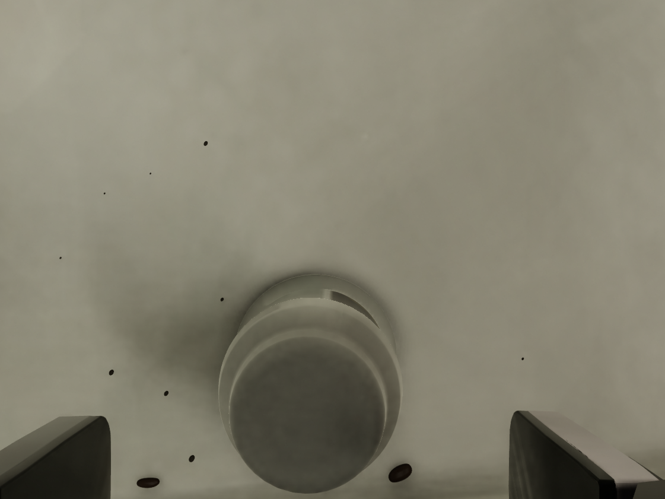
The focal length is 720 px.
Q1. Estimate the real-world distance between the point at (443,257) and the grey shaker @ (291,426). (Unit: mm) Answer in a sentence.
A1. The actual distance between the point at (443,257) and the grey shaker @ (291,426) is close to 86 mm.

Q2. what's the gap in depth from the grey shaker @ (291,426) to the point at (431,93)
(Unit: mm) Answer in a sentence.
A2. The point at (431,93) is farther from the camera than the grey shaker @ (291,426) by 71 mm.

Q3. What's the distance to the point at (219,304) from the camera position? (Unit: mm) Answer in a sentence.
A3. From the lens, the point at (219,304) is about 198 mm away.

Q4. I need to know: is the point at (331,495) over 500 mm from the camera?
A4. no

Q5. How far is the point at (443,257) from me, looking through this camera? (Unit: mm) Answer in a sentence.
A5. The estimated depth of the point at (443,257) from the camera is 198 mm.

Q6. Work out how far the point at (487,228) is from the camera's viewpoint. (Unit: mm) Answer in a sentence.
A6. Seen from the camera, the point at (487,228) lies at a depth of 198 mm.

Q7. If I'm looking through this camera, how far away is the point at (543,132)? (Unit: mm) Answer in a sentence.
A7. The estimated depth of the point at (543,132) from the camera is 198 mm.

